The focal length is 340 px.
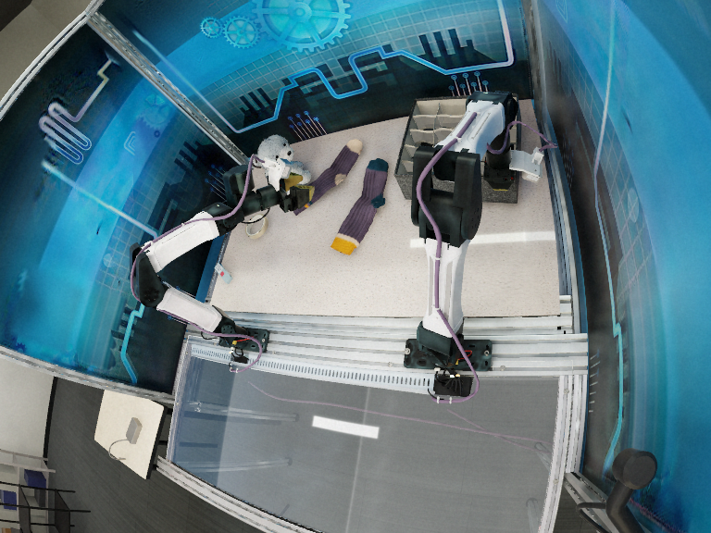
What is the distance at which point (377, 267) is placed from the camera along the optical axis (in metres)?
0.90

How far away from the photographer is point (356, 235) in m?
0.96

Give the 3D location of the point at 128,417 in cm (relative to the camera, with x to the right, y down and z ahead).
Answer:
(-92.4, 61.6, 108.4)

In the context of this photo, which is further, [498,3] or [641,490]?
[498,3]

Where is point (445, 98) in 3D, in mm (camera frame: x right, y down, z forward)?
(269, -501, 913)

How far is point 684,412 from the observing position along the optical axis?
0.590 feet

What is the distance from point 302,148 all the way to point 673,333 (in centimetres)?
127.3

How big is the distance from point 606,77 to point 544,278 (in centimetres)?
47.7

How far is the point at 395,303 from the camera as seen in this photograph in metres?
0.84

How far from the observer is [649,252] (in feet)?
0.94

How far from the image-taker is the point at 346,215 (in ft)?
3.36

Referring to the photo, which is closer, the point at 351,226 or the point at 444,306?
the point at 444,306

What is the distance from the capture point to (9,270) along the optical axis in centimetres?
57.7

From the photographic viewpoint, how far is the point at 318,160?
3.901 ft

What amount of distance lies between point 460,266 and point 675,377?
14.00 inches

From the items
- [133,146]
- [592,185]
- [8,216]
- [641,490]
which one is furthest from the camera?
[133,146]

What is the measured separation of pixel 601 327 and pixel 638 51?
469 mm

